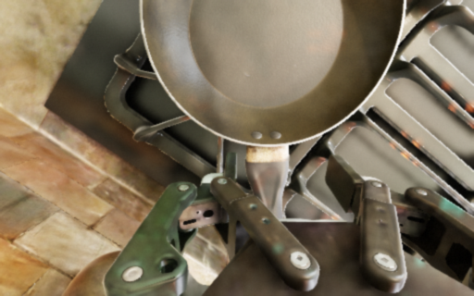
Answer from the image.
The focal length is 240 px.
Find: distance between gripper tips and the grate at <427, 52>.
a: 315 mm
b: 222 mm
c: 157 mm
b
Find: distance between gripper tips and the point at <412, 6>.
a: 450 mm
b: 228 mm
b
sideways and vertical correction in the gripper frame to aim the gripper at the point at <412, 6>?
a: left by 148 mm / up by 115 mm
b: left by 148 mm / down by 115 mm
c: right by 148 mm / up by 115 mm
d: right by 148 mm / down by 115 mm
c
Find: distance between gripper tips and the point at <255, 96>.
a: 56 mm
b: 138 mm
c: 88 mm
c
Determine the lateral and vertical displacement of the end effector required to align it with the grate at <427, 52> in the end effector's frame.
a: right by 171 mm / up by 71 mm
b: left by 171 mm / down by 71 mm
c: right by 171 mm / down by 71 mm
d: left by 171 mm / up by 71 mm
a
